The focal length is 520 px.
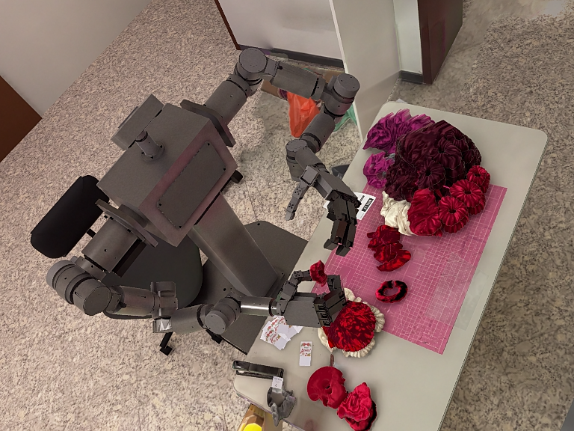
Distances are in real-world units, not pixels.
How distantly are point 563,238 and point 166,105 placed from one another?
1.826m

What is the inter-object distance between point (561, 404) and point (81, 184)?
2.092m

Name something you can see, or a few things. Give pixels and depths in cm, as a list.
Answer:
- grey scrunchie (274, 398): 155.4 cm
- red scrunchie (319, 277): 134.7 cm
- burgundy scrunchie (424, 164): 167.2 cm
- clear plastic bag (459, 295): 156.5 cm

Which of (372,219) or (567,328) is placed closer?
(372,219)

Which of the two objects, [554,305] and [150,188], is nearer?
[150,188]

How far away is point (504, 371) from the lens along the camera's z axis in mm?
2105

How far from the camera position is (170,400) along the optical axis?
2433 millimetres

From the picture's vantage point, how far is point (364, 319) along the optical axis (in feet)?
5.083

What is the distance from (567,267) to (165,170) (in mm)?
1797

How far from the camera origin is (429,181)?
1651mm

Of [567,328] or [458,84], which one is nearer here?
[567,328]

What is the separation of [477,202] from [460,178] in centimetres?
10.7

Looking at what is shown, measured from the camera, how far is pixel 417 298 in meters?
1.598

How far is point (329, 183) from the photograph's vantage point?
1268 millimetres

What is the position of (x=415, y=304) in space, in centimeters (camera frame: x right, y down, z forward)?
(39.4, 27.3, 159.0)

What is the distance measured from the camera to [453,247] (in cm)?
165.2

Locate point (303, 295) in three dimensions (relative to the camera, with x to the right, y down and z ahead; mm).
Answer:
(42, 206, 1348)

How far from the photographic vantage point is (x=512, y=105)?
275.2 centimetres
